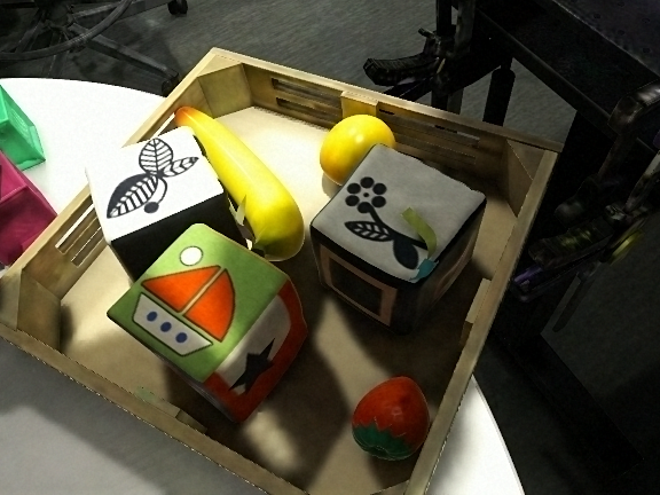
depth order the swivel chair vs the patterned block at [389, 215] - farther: The swivel chair.
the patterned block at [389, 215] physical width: 9.4 cm.
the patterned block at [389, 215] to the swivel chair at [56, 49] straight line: 143.0 cm.
